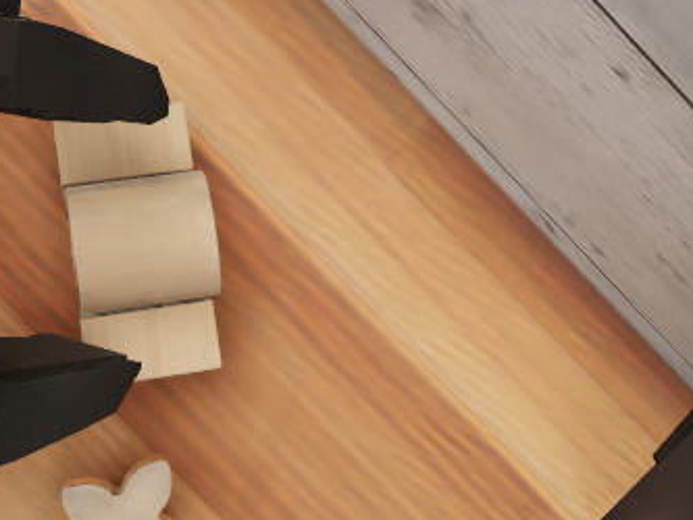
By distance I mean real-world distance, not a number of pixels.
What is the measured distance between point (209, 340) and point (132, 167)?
0.04m

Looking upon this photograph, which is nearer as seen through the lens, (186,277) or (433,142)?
(186,277)

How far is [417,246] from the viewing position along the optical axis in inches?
14.13

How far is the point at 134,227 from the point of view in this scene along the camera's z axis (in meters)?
0.30

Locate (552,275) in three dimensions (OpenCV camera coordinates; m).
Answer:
(0.053, 0.004, 0.364)

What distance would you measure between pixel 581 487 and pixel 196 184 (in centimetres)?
12.8

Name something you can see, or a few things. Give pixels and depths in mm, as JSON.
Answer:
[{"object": "wooden cylinder", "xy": [167, 242], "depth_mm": 305}, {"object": "wooden plus", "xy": [134, 518], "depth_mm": 318}]

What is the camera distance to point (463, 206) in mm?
362

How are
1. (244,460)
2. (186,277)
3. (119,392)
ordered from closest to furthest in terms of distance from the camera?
(119,392) → (186,277) → (244,460)

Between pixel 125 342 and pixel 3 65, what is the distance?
0.306 ft

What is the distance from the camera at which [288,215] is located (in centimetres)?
35.4

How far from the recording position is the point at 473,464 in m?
0.36

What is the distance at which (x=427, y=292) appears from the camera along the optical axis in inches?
14.11

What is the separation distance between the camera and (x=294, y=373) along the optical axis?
1.153 feet

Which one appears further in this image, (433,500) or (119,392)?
(433,500)

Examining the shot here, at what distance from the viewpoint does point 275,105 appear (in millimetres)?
356

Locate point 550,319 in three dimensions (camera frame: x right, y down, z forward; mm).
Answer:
(52, 15, 363)

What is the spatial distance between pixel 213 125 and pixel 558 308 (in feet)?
0.33
